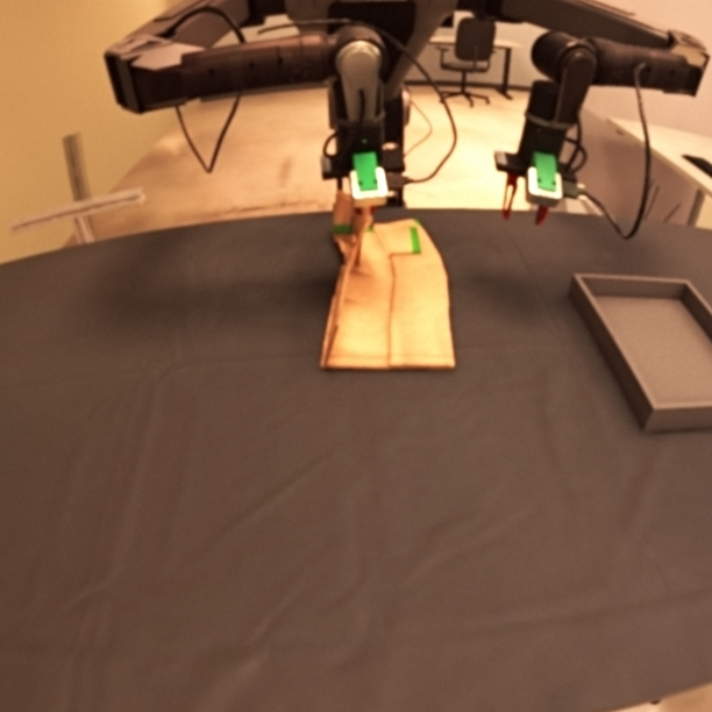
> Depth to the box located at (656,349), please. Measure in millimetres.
632mm
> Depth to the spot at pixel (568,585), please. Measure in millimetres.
394mm
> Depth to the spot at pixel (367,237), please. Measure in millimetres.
868mm
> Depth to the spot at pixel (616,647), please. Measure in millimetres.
343mm
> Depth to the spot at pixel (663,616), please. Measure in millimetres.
357mm
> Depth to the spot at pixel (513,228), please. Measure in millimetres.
915mm
